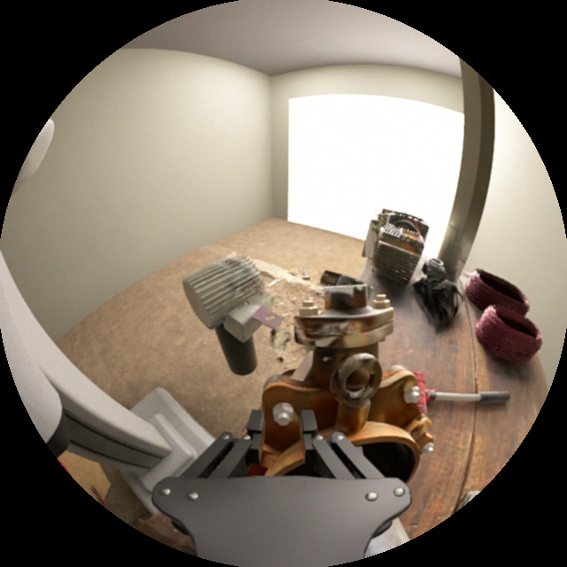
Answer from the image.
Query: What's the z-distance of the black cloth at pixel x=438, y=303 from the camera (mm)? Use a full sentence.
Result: The black cloth at pixel x=438, y=303 is at a depth of 391mm.
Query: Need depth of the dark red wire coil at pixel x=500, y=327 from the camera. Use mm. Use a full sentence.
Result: Measured from the camera, the dark red wire coil at pixel x=500, y=327 is 259mm away.
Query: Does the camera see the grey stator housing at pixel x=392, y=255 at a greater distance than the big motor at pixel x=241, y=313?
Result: No.
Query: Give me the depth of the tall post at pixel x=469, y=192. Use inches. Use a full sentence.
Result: Along the camera's viewing axis, the tall post at pixel x=469, y=192 is 14.9in out.
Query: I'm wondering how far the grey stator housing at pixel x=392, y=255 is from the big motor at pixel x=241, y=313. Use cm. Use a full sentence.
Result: The distance separating the big motor at pixel x=241, y=313 and the grey stator housing at pixel x=392, y=255 is roughly 58.4cm.
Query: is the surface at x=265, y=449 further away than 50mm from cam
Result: Yes.
